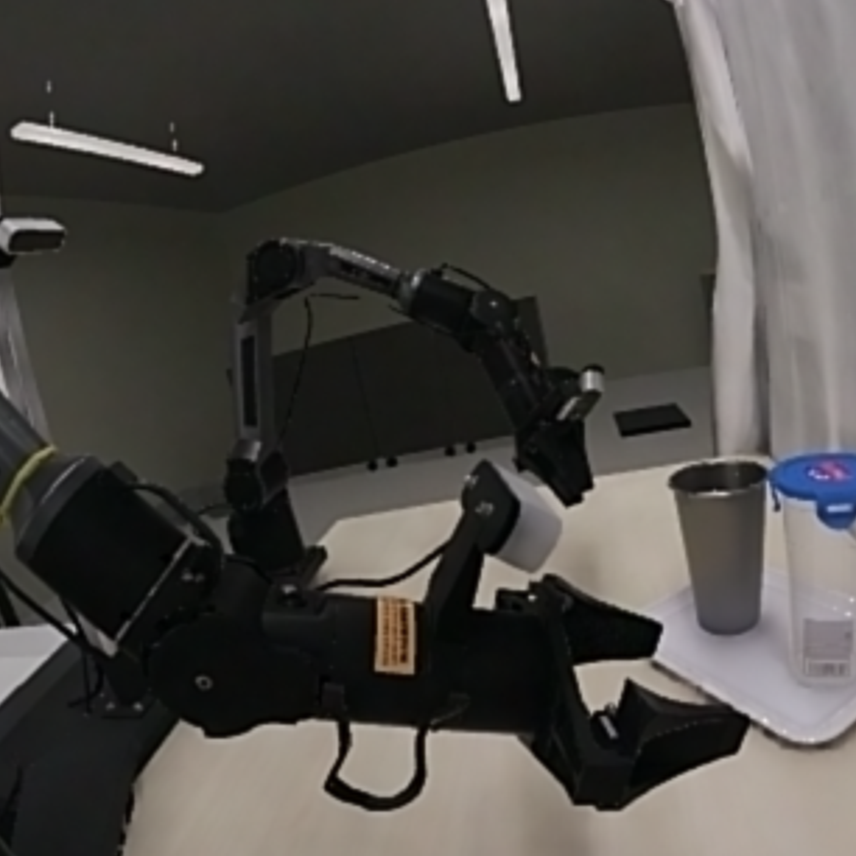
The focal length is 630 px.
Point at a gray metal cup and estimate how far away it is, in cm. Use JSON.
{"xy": [714, 541], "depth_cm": 51.5}
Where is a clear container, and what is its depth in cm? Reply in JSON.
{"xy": [826, 616], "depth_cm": 42.8}
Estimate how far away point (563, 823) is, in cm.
39.1
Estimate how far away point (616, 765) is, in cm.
21.1
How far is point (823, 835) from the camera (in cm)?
32.7
